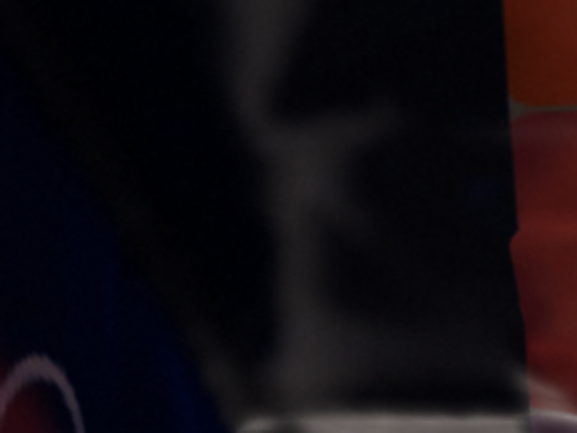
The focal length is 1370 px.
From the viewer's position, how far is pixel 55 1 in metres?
0.092

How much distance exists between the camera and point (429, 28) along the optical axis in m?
0.091

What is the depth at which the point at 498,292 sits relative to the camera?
0.395ft

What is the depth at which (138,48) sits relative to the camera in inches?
3.75

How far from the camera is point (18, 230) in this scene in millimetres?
91

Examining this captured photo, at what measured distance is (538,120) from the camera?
0.096m
